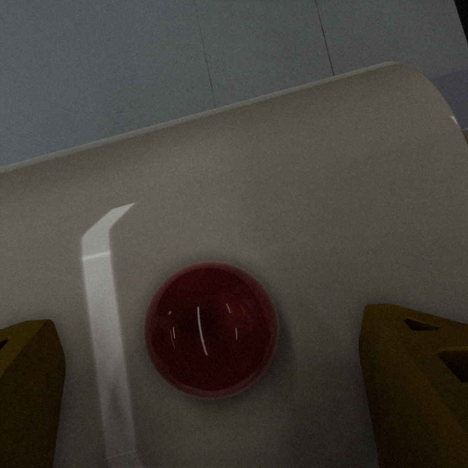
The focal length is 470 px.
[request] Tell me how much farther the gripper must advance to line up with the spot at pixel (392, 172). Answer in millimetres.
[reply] 32
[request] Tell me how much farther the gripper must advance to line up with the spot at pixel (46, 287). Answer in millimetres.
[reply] 16
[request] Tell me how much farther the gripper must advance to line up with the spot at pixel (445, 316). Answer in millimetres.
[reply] 7
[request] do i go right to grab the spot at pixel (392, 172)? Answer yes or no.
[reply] Yes.
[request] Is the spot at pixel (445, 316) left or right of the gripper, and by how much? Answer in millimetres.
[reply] 52 right
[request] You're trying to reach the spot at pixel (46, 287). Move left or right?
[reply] left
